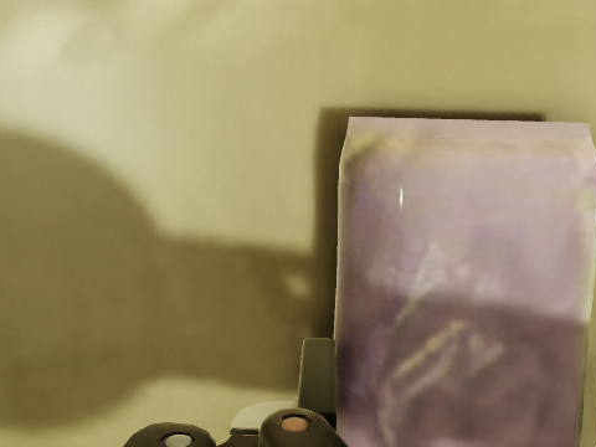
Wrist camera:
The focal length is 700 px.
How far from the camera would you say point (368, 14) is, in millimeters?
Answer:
Looks like 153 mm.
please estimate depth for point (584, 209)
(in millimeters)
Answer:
That's 140 mm.
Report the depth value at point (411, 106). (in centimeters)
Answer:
Around 15.7 cm.
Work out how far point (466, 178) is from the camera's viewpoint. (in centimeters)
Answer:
The camera is 14.1 cm from point (466, 178).
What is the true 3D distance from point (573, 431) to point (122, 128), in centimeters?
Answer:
They're about 12.2 cm apart.
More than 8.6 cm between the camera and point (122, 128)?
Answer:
Yes.
